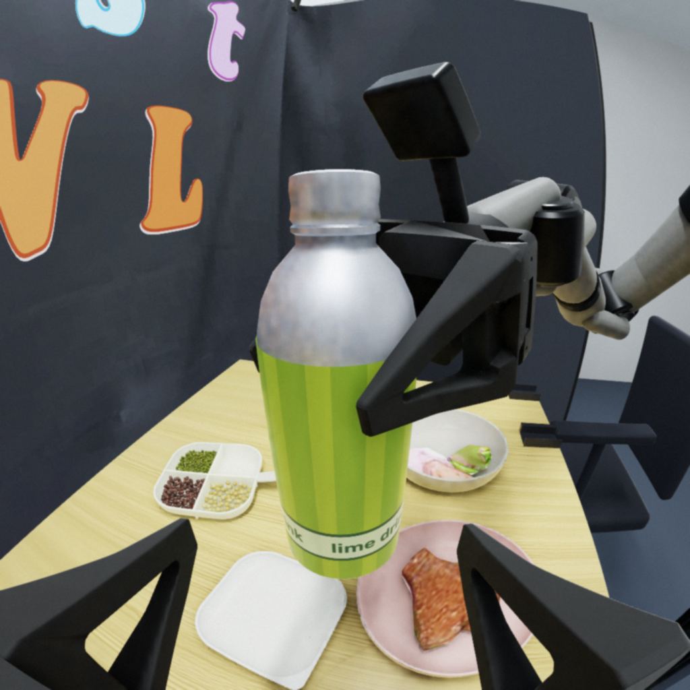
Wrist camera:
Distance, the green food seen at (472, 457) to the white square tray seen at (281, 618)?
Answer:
375 mm
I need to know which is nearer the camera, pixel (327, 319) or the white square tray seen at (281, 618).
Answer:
pixel (327, 319)
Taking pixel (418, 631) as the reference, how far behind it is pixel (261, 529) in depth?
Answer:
148 mm
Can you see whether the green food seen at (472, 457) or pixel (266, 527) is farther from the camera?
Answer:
the green food seen at (472, 457)
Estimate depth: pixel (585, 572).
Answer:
298 mm
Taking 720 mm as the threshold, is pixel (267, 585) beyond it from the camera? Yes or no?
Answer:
no
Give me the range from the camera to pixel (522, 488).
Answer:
458 mm
